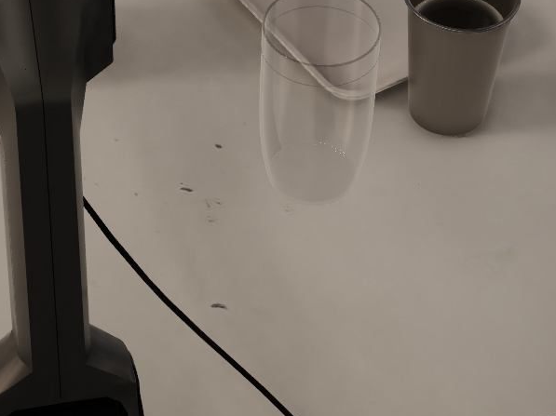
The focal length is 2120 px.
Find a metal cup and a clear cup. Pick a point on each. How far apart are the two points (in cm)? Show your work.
Metal cup: at (445, 19), depth: about 163.6 cm
Clear cup: at (298, 37), depth: about 158.1 cm
Difference in the image plane: about 11.3 cm
Depth difference = 163.6 - 158.1 = 5.5 cm
Distance = sqrt(difference in the image plane^2 + depth difference^2) = sqrt(11.3^2 + 5.5^2) = 12.6 cm
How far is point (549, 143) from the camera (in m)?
1.675
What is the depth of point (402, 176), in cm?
164.0
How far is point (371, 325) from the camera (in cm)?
153.2
